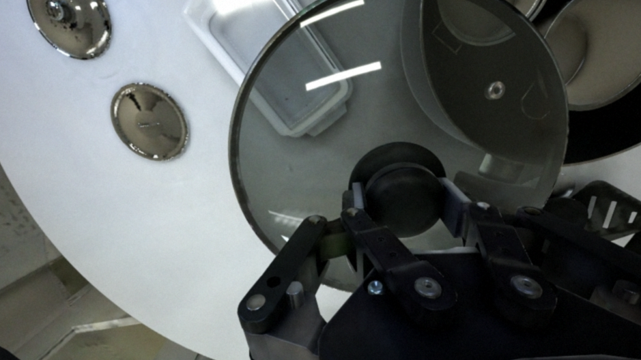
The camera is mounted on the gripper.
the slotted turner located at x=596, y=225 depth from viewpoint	28.9cm.
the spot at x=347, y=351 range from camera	5.9cm.
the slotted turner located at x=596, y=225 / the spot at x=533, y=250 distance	31.5cm.
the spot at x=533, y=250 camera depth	10.3cm.
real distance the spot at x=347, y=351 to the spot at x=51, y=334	168.2cm.
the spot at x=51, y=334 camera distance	110.4cm.
